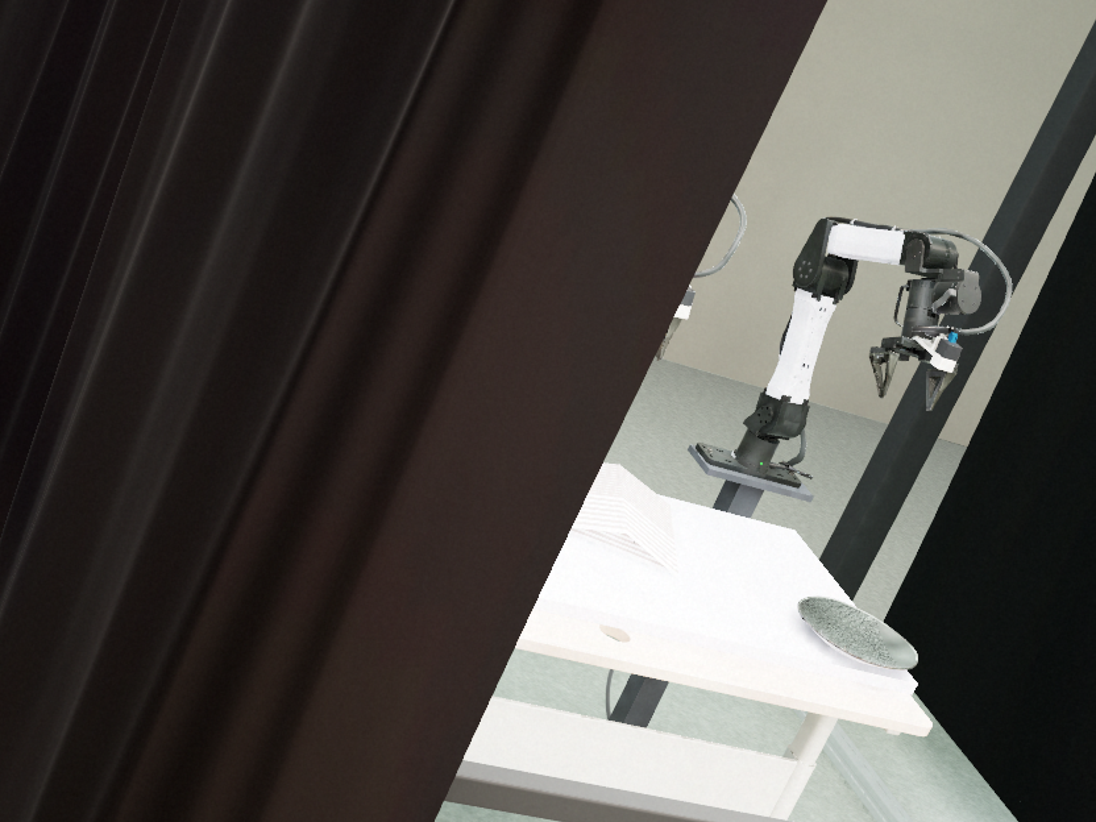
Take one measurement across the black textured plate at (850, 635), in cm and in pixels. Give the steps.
Real span ≈ 20.8 cm
Edge pixels: (797, 604), (916, 664)
Apparent span = √((916 - 797)² + (664 - 604)²) = 133 px
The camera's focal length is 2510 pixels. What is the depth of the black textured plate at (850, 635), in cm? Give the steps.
Distance from the camera = focal length · real span / apparent span = 2510 · 20.8 / 133 = 392.5 cm
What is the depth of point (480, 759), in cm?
385.6
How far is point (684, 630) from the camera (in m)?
3.739
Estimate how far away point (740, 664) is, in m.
3.768
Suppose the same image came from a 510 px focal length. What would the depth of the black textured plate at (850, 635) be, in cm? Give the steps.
Distance from the camera = focal length · real span / apparent span = 510 · 20.8 / 133 = 79.8 cm
